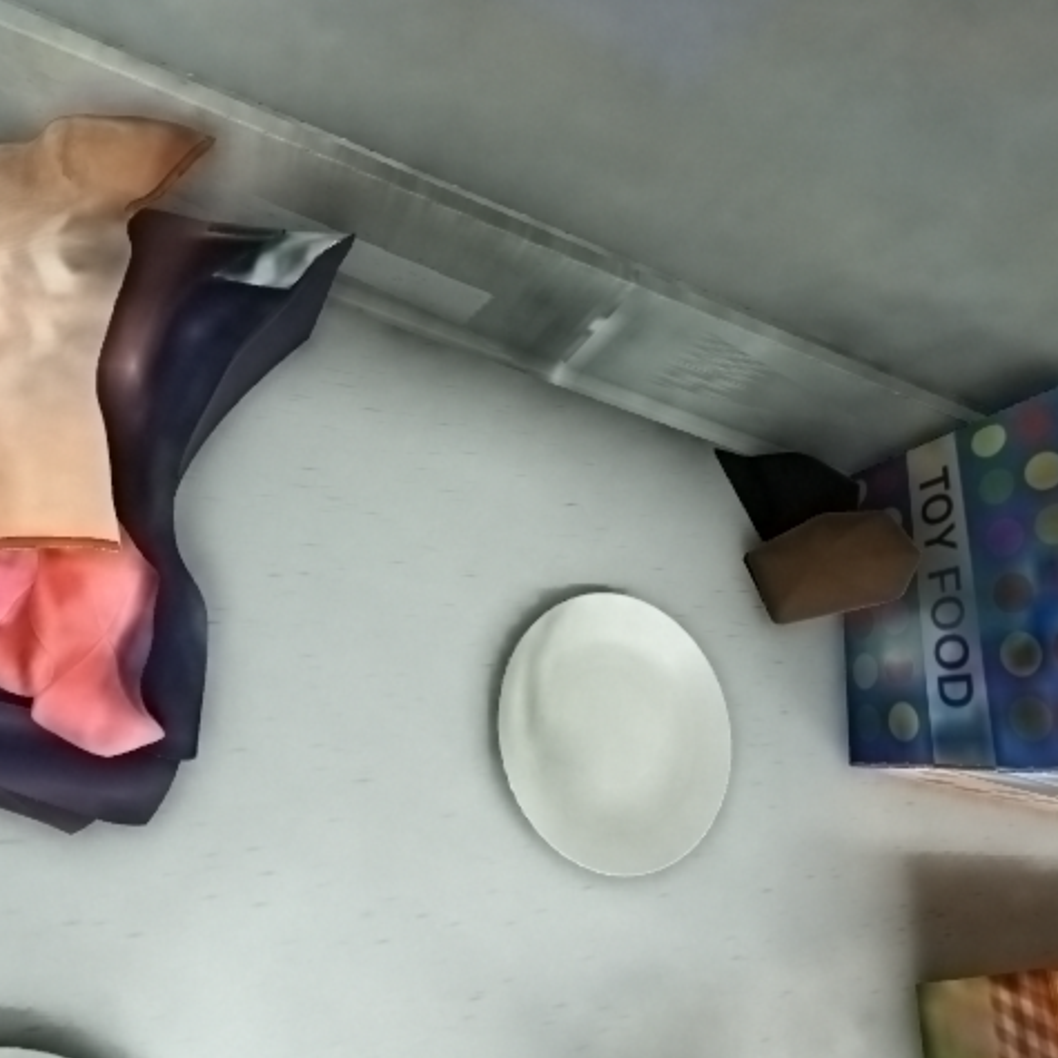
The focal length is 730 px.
Q1. Quick one: is the brown toy at (865, 571) under 3 inches wide?
A) No
B) Yes
A1. B

Q2. What is the distance between the white saucer at (642, 740) and the pink cloth at (14, 618), measured point to point?
A) 12 inches
B) 7 inches
A2. A

Q3. Which is the more distant of the pink cloth at (14, 618) and the brown toy at (865, 571)?
A) the pink cloth
B) the brown toy
A3. B

Q4. what is distance of the white saucer to the camera
A) 31 inches
B) 16 inches
A4. B

Q5. Roughly how long would you say the brown toy at (865, 571) is?
A) 4 inches
B) 7 inches
C) 14 inches
D) 2 inches
A5. A

